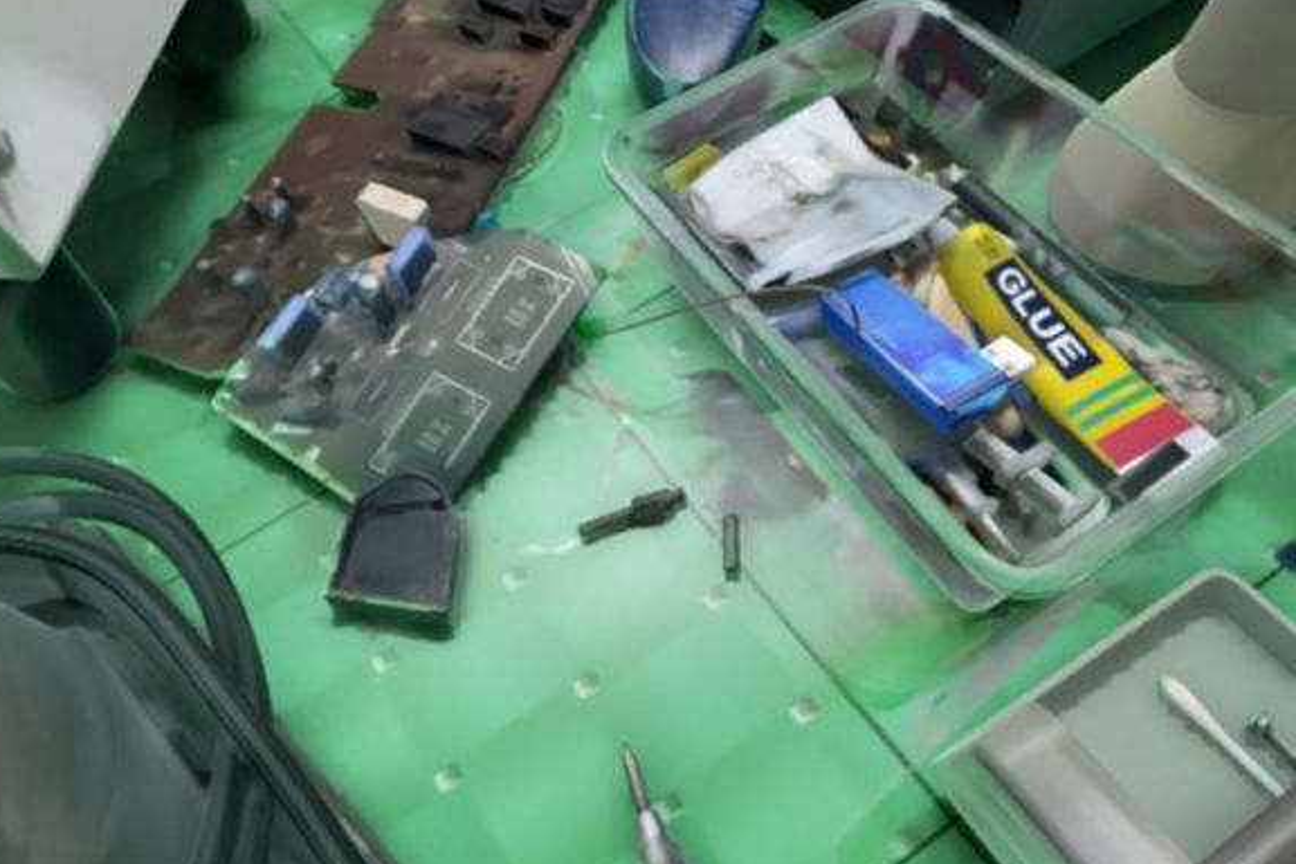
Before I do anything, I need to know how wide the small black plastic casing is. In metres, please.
Around 0.035 metres across.
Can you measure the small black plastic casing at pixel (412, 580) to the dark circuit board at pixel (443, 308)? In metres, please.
I get 0.086 metres.
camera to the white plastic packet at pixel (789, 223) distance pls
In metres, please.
Around 0.245 metres.
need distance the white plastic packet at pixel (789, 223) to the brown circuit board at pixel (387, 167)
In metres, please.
Just about 0.149 metres.
